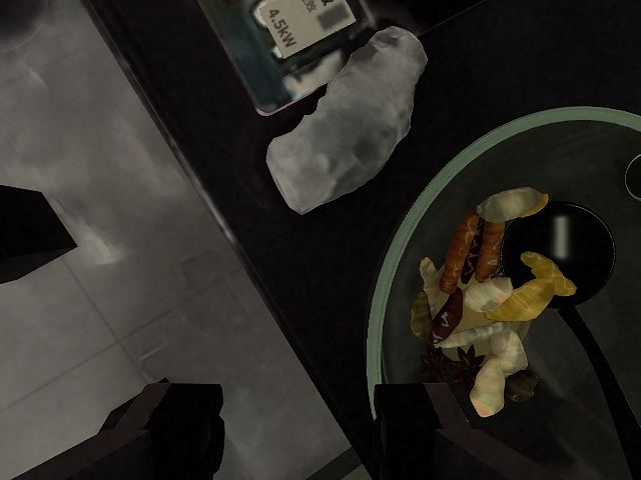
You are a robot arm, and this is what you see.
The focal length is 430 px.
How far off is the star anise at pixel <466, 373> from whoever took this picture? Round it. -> about 26 centimeters
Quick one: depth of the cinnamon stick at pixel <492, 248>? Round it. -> about 25 centimeters
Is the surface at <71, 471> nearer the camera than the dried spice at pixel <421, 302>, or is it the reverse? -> the surface at <71, 471>
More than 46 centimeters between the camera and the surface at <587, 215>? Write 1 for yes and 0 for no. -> 0
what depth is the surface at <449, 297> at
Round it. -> about 26 centimeters
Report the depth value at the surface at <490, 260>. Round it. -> about 25 centimeters
